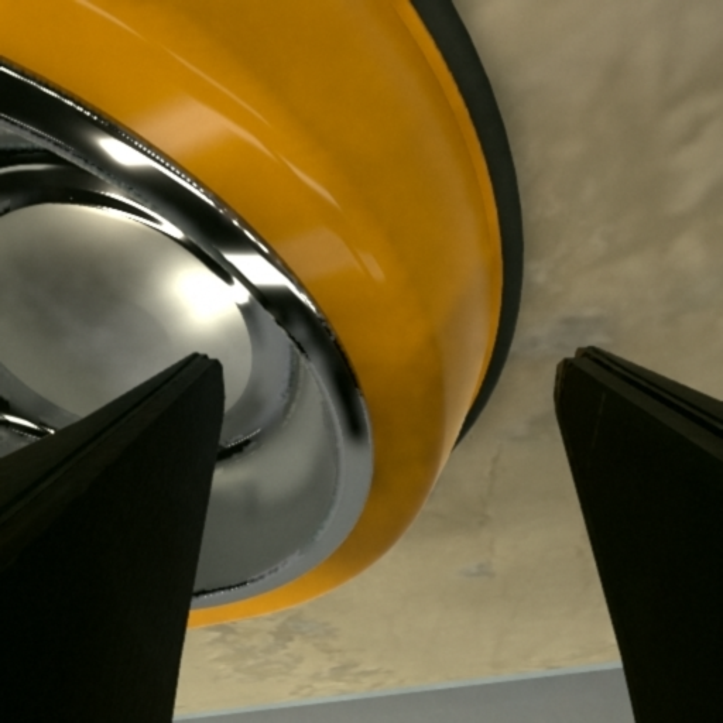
### Compute the depth of pixel x=352, y=682 in camera coordinates. Report lengths in metres.
About 0.299 m

### How far back from the lens is pixel x=583, y=544? Report lengths in metres.
About 0.183 m

### I'd like the distance from the camera to pixel x=518, y=366. Report lengths in metres.
About 0.122 m

### Is the gap between the camera and pixel x=315, y=448 smaller than 0.04 m? Return a boolean.
False

### Estimate the camera's range to pixel x=465, y=274. Report lengths in metres.
About 0.074 m

